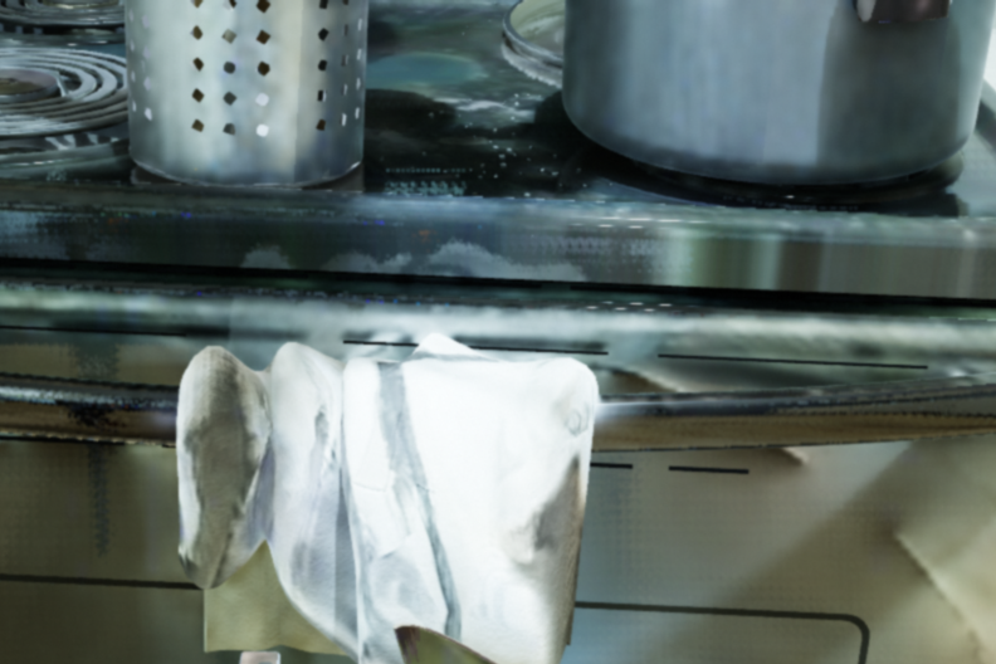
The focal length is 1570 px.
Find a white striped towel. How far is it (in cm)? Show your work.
Location: (414, 474)
Edge pixels: (178, 491), (582, 535)
Size in the image = sqrt((582 - 178)^2 + (535 - 491)^2) = 406 px
Real size: about 17.9 cm
Depth = focal length * real size / size in the image = 1570 * 17.9 / 406 = 69.2 cm
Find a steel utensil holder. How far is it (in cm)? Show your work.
Location: (294, 55)
Edge pixels: (128, 94), (364, 94)
Size in the image = 364 - 128 = 236 px
Real size: about 11.6 cm
Depth = focal length * real size / size in the image = 1570 * 11.6 / 236 = 77.2 cm
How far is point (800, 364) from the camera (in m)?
0.759
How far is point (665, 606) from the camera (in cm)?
82.2
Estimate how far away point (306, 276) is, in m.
0.764
